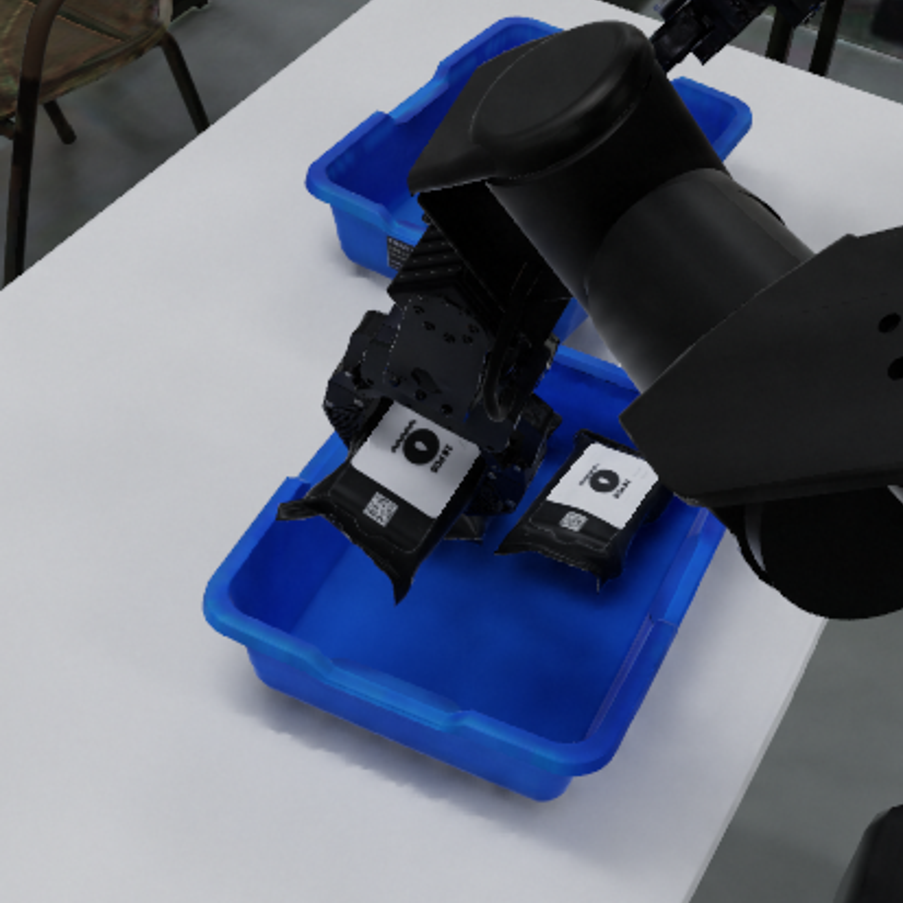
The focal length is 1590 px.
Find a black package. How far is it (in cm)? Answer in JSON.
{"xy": [600, 495], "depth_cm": 99.7}
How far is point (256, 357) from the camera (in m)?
1.113
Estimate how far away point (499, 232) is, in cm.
61.5
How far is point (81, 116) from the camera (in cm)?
262.4
